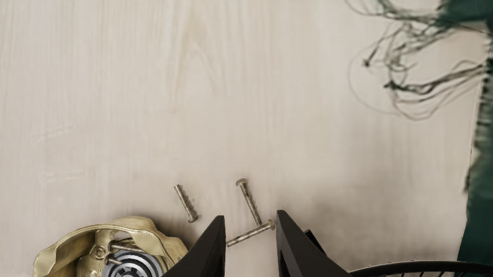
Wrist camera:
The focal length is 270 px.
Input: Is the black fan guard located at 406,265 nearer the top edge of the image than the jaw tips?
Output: no
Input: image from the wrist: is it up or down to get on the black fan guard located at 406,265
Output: down
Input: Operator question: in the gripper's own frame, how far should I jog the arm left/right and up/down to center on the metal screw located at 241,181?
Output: left by 0.5 cm, down by 2.1 cm
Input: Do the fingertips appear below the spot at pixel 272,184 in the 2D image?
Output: yes
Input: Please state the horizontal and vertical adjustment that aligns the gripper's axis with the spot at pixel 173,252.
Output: left by 4.5 cm, down by 5.3 cm
